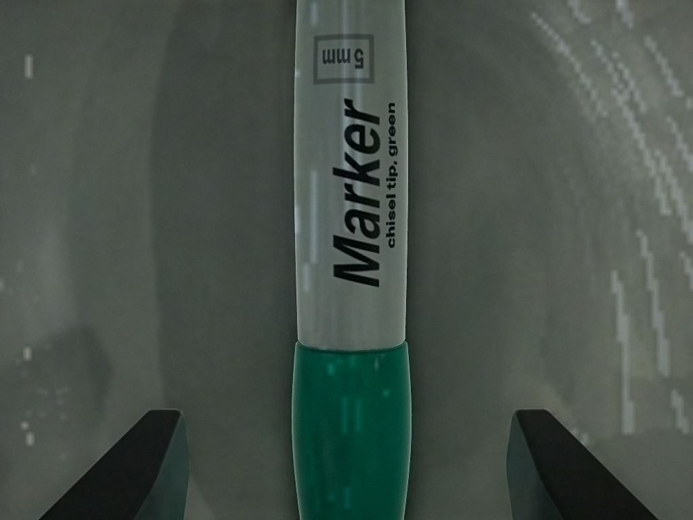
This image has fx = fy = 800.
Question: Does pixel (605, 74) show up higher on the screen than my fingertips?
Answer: yes

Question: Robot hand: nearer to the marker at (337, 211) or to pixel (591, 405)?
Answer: marker at (337, 211)

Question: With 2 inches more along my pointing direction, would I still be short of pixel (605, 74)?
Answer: yes

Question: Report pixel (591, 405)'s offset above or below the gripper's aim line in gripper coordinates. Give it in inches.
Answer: 1.5 down

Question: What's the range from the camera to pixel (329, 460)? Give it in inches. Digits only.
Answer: 5.5

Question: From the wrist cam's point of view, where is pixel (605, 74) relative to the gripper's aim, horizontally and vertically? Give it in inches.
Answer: 2.0 right and 0.9 up

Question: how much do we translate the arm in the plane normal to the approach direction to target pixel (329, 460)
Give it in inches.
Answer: 0.1 left and 1.2 down

